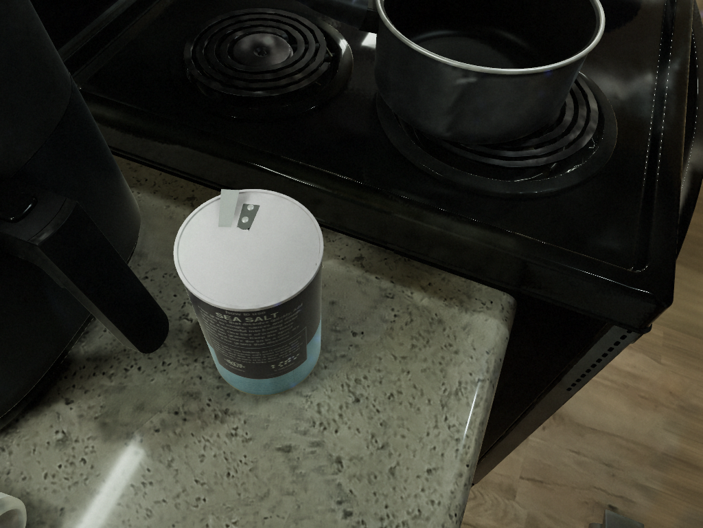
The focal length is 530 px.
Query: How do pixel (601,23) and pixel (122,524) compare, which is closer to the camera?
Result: Pixel (122,524).
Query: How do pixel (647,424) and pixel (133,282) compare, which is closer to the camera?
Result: Pixel (133,282).
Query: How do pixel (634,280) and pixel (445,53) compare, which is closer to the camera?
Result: Pixel (634,280).
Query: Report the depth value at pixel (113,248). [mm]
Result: Approximately 329mm.
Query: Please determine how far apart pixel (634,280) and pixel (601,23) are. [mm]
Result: Approximately 210mm.
